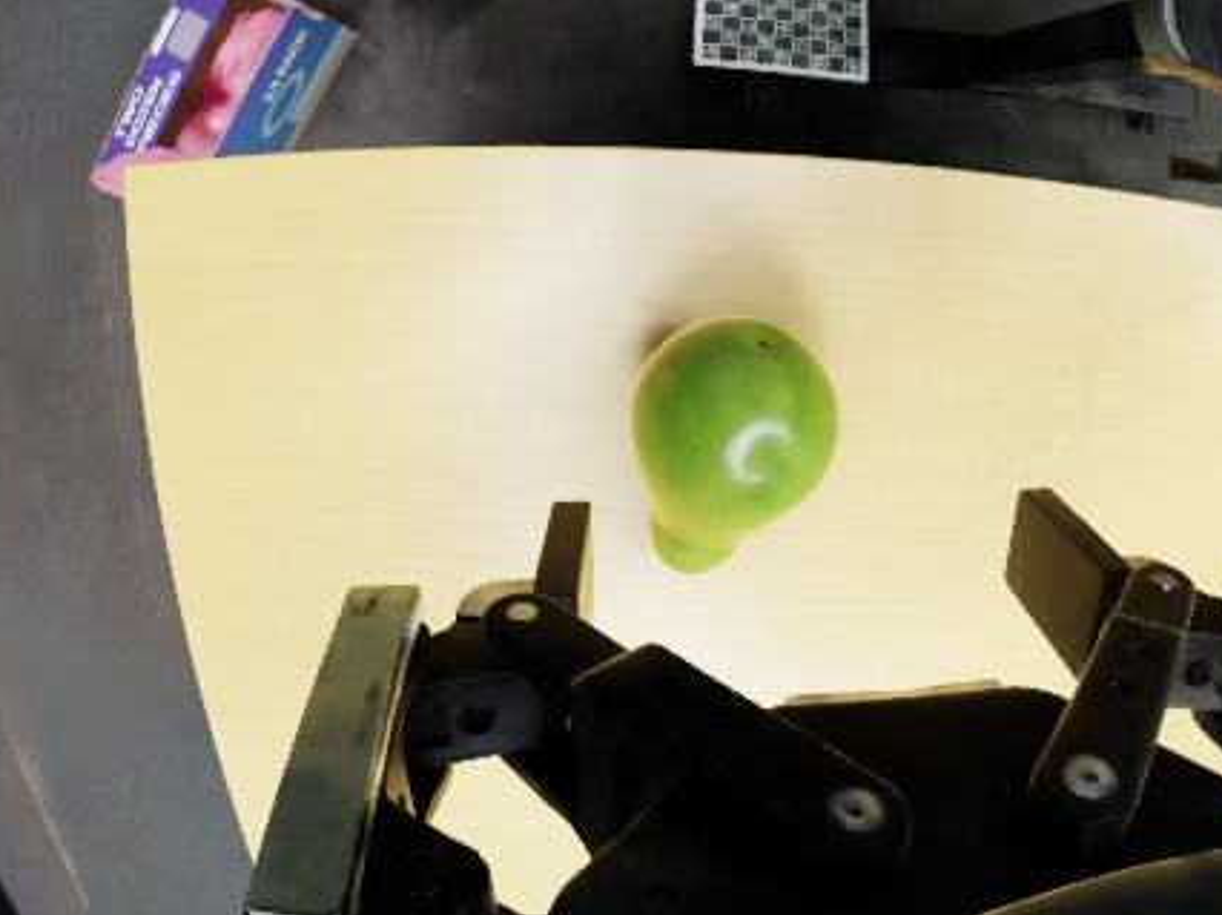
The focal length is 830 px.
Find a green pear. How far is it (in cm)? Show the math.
Pixel: (701, 394)
Edges: (715, 318), (756, 533)
Size in pixels = √((756 - 715)² + (533 - 318)²) = 219 px
Real size ≈ 6.7 cm
Depth = focal length × real size / size in pixels = 830 × 6.7 / 219 = 25.4 cm
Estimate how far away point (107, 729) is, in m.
1.292
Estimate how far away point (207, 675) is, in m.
0.341
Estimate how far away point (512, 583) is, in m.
0.133
